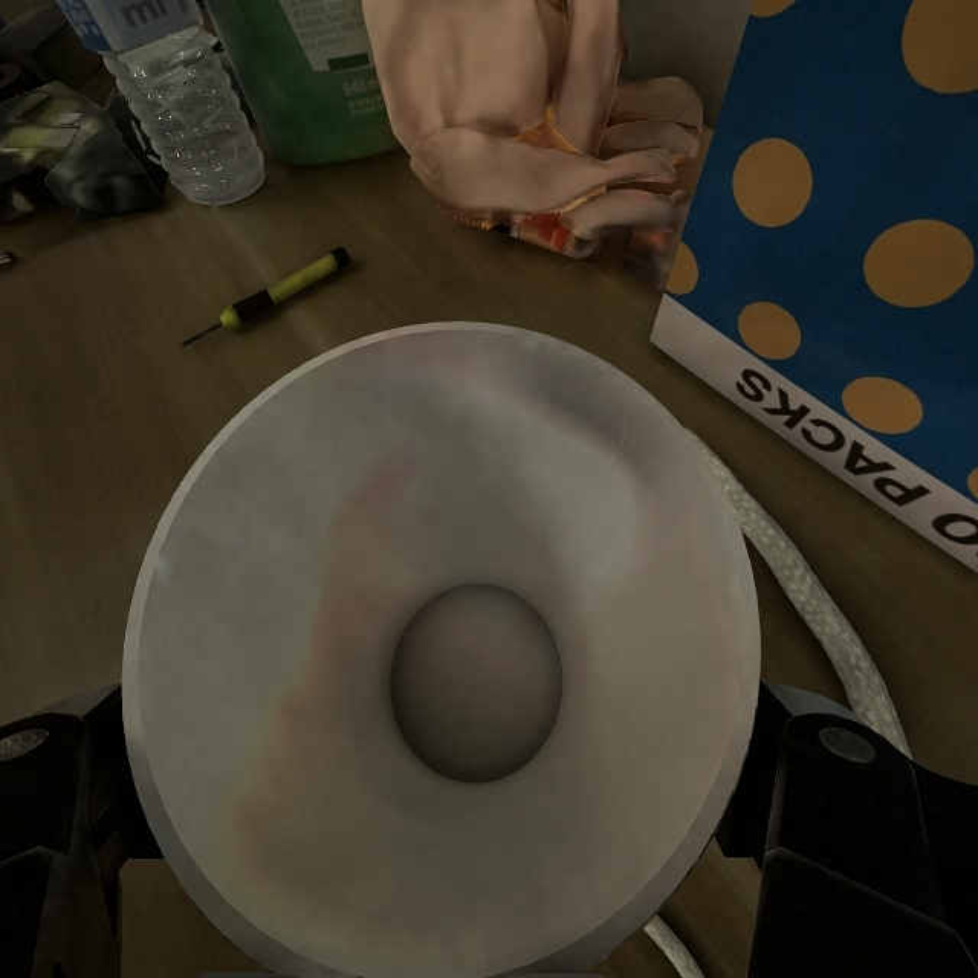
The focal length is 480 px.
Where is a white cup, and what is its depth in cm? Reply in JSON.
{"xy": [535, 700], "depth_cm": 15.6}
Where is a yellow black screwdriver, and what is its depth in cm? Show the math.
Position in the image: (234, 318)
Endpoints: (180, 345), (348, 254)
Span in pixels = sqrt((348 - 180)^2 + (345 - 254)^2) = 191 px
Actual span ≈ 11.0 cm
Depth = focal length * actual span / span in pixels = 480 * 11.0 / 191 = 27.6 cm
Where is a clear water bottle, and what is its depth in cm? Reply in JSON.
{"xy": [170, 34], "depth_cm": 25.7}
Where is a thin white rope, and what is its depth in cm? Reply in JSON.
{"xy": [657, 928], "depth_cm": 15.4}
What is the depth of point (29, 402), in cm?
26.6
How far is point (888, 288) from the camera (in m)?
0.15
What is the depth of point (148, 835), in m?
0.06
